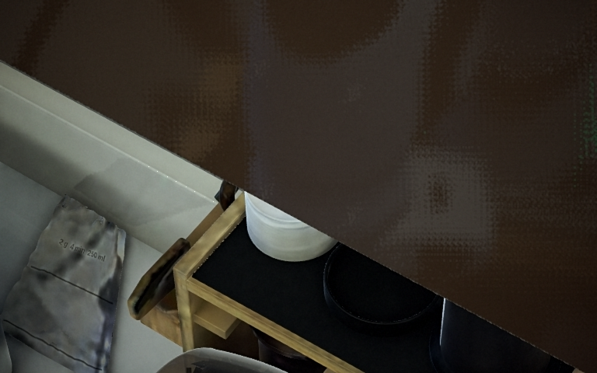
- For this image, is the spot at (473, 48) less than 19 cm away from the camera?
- No
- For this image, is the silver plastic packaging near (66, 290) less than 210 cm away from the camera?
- Yes
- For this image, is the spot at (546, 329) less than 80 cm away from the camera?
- Yes
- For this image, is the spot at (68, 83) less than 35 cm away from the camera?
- No
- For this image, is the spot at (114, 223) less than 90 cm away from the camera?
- No
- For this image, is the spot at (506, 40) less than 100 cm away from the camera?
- Yes
